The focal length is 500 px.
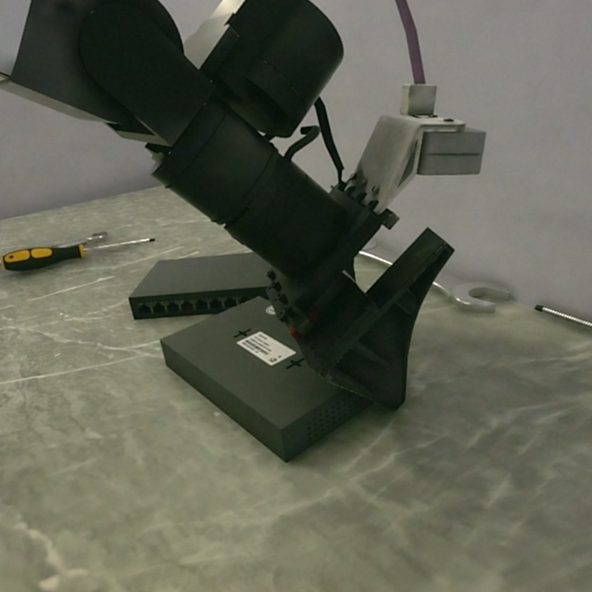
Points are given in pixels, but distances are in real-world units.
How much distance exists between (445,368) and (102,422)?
24.7 cm

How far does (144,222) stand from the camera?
2.712ft

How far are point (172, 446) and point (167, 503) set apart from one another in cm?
4.7

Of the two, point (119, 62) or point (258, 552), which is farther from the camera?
point (258, 552)

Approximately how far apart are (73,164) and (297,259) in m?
0.905

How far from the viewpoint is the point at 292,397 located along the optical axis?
30.6 cm

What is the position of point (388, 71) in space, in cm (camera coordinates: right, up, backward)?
(9.3, 22.6, -49.8)

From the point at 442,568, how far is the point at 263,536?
0.086 meters

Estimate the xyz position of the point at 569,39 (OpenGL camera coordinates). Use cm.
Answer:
(18.8, 17.6, -34.1)

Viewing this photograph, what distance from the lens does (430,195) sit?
1.642ft

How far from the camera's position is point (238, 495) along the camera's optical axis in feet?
0.899

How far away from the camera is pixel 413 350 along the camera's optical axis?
386mm

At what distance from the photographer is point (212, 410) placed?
34.5cm

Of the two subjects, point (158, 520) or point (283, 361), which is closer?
point (158, 520)

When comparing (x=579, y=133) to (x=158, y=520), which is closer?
(x=158, y=520)

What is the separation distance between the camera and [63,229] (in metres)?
0.843

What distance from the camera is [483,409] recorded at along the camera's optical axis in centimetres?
31.6
